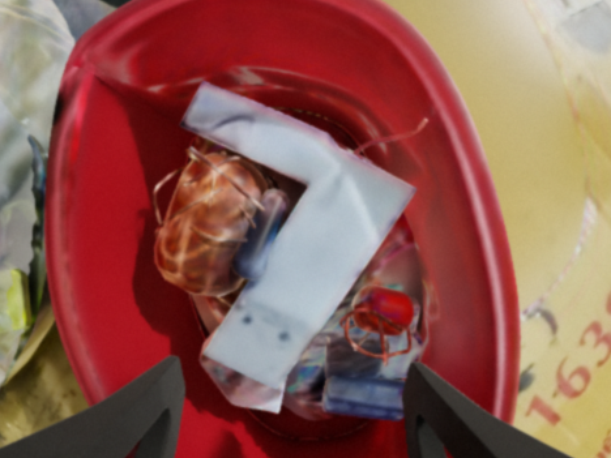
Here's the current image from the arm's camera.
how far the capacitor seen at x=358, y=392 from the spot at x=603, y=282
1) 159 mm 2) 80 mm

1)

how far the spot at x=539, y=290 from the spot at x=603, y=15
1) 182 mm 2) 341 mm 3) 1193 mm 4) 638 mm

1)

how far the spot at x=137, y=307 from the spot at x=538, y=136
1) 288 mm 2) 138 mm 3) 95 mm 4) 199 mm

4)

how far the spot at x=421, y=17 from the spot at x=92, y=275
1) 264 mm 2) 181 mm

2)

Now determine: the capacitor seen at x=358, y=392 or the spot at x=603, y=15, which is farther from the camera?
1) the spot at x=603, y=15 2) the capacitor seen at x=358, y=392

1)

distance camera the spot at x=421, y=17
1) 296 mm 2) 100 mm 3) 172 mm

3)

